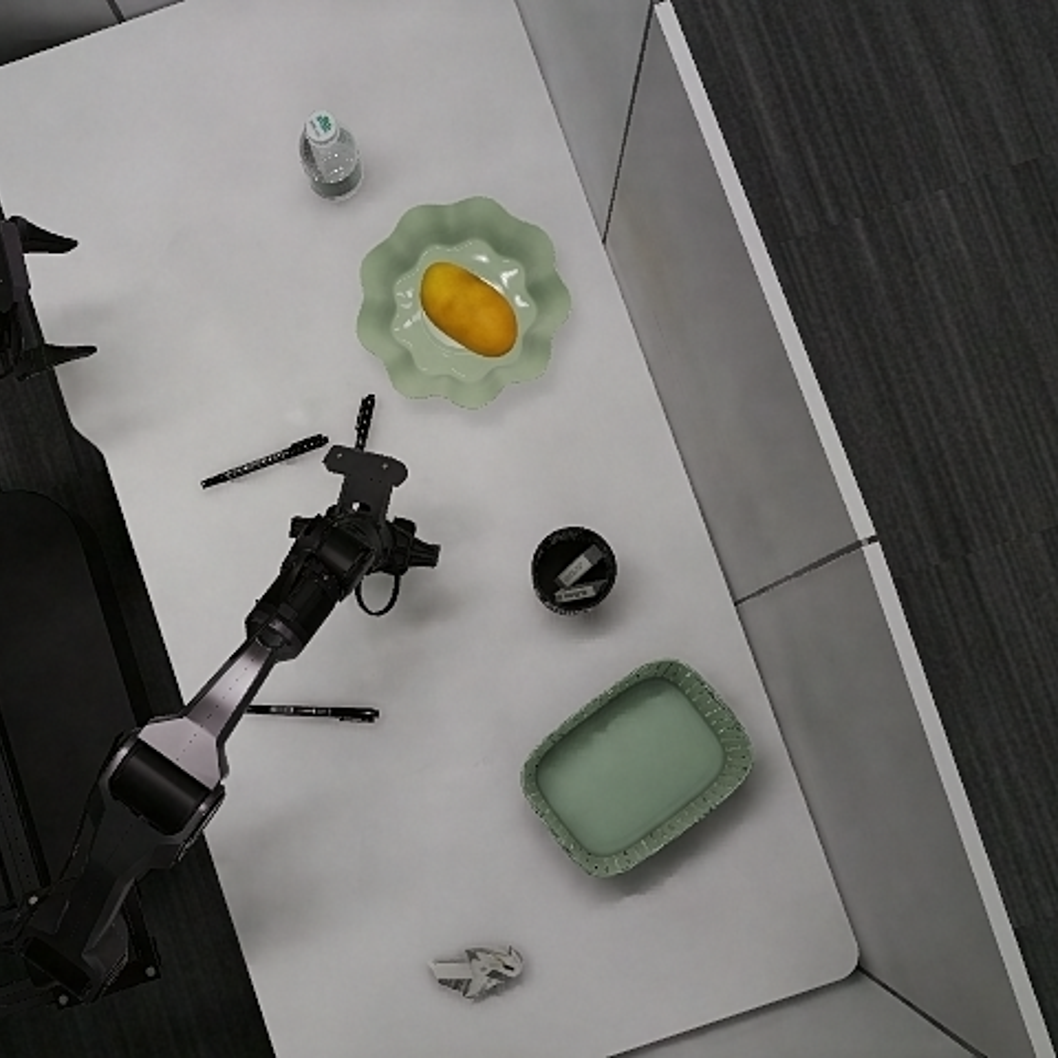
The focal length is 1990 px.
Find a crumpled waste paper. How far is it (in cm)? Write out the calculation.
Location: (483, 968)
Edge pixels: (440, 983), (519, 956)
Size in pixels = √((519 − 440)² + (983 − 956)²) = 83 px
Physical size ≈ 8.4 cm
Depth = focal length × physical size ÷ size in pixels = 1990 × 8.4 ÷ 83 = 201.4 cm
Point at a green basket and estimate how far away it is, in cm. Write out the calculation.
Location: (649, 752)
Edge pixels: (551, 831), (724, 701)
Size in pixels = √((724 − 551)² + (831 − 701)²) = 216 px
Physical size ≈ 21.6 cm
Depth = focal length × physical size ÷ size in pixels = 1990 × 21.6 ÷ 216 = 199.0 cm
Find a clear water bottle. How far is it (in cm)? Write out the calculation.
Location: (336, 181)
Edge pixels: (304, 171), (359, 154)
Size in pixels = √((359 − 304)² + (171 − 154)²) = 58 px
Physical size ≈ 5.8 cm
Depth = focal length × physical size ÷ size in pixels = 1990 × 5.8 ÷ 58 = 199.0 cm
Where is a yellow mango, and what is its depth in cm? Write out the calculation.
Location: (466, 311)
Edge pixels: (423, 280), (515, 341)
Size in pixels = √((515 − 423)² + (341 − 280)²) = 110 px
Physical size ≈ 11.7 cm
Depth = focal length × physical size ÷ size in pixels = 1990 × 11.7 ÷ 110 = 211.7 cm
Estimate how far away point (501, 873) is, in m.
2.03
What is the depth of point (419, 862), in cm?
204.1
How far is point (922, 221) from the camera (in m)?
2.82
